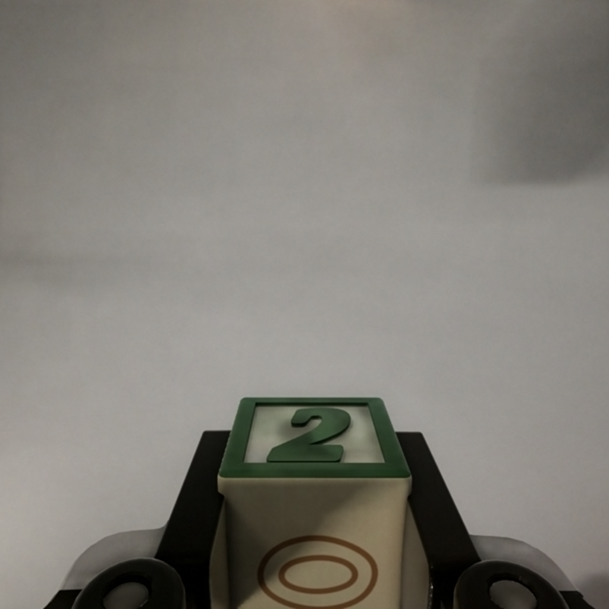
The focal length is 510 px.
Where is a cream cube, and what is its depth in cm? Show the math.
Location: (351, 481)
Endpoints: (224, 503), (406, 503)
Size in pixels = 406 - 224 = 182 px
Real size ≈ 2.8 cm
Depth = focal length × real size / size in pixels = 510 × 2.8 / 182 = 7.8 cm
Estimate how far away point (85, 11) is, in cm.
14.7
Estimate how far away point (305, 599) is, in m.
0.08
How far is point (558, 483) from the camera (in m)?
0.18
